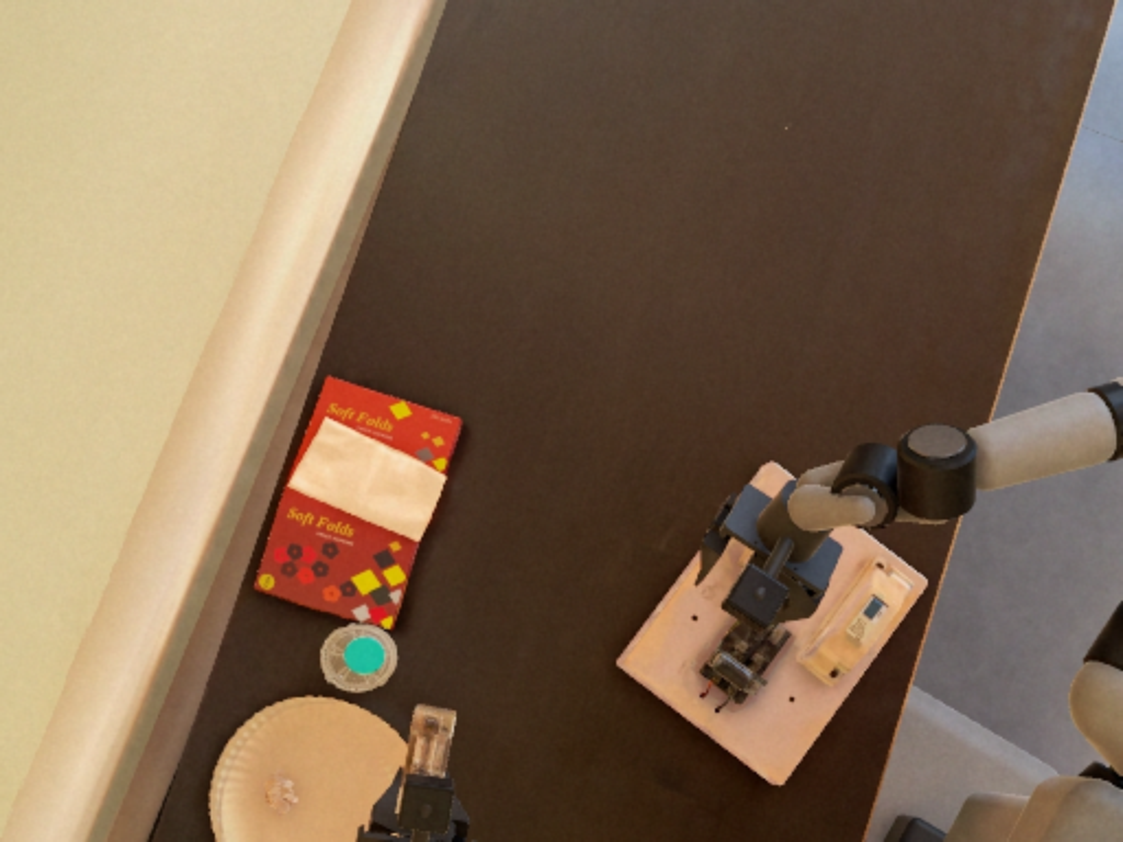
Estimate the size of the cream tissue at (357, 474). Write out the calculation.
Real size ≈ 13.0 cm
Edge pixels: (307, 451), (433, 510)
Size in pixels = sqrt((433 - 307)^2 + (510 - 451)^2) = 139 px
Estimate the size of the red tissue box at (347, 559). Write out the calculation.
Real size ≈ 13.5 cm
Edge pixels: (270, 534), (407, 580)
Size in pixels = sqrt((407 - 270)^2 + (580 - 534)^2) = 145 px
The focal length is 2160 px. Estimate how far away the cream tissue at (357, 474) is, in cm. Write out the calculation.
Distance from the camera = focal length * real size / size in pixels = 2160 * 13.0 / 139 = 202.0 cm
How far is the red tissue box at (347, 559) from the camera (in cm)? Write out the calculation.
Distance from the camera = focal length * real size / size in pixels = 2160 * 13.5 / 145 = 201.1 cm
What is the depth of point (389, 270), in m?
2.084
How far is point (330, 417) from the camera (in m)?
2.037
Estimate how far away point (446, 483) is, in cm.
206.3
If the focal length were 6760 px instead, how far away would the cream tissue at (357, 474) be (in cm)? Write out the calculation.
Distance from the camera = focal length * real size / size in pixels = 6760 * 13.0 / 139 = 632.2 cm
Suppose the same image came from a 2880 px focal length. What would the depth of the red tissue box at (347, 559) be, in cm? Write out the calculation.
Distance from the camera = focal length * real size / size in pixels = 2880 * 13.5 / 145 = 268.1 cm
